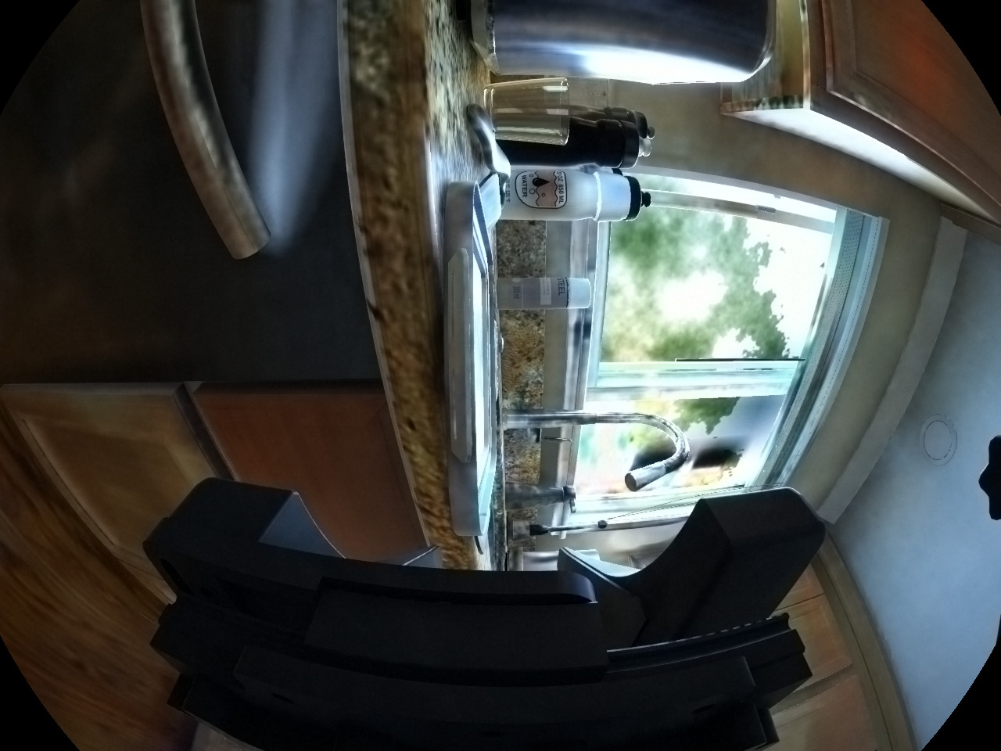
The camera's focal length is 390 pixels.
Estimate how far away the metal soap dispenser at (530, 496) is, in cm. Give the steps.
Real size ≈ 19.7 cm
Edges: (505, 495), (575, 498)
Apparent size = √((575 - 505)² + (498 - 495)²) = 70 px
Distance from the camera = focal length · real size / apparent size = 390 · 19.7 / 70 = 109.8 cm
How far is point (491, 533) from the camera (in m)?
1.017
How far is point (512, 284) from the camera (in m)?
0.698
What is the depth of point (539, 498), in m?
1.035
